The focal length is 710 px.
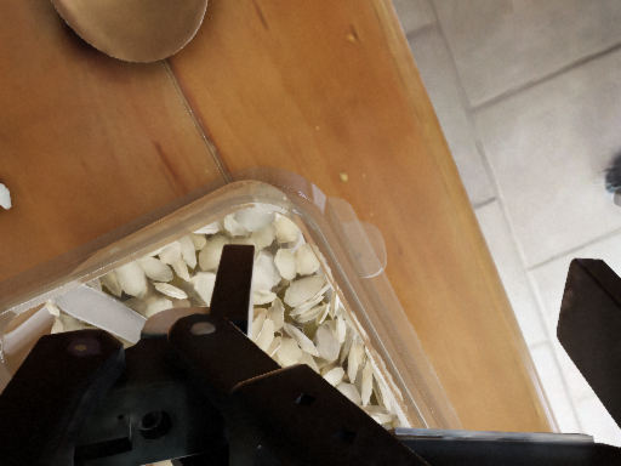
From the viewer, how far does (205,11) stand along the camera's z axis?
0.267 metres

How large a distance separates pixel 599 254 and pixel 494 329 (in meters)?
1.050

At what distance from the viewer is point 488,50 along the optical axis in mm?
1139

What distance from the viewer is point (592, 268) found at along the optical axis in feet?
0.518

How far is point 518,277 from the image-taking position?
1284 mm

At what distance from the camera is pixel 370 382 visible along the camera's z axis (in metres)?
0.287

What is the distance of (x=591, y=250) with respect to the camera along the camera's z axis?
1.273 meters

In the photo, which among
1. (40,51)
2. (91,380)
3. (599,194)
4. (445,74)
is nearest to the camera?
(91,380)

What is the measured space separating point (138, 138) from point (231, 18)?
0.194ft

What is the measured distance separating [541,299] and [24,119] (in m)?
1.166

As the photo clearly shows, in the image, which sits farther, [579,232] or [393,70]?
[579,232]

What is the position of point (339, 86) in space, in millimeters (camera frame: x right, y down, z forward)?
(11, -57, 279)

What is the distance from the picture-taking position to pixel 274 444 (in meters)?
0.092

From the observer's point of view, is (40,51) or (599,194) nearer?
(40,51)

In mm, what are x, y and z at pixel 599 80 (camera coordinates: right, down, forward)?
(472, -249, 1166)

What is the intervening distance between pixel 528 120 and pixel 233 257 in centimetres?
111.5

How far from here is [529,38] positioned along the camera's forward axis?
1136 millimetres
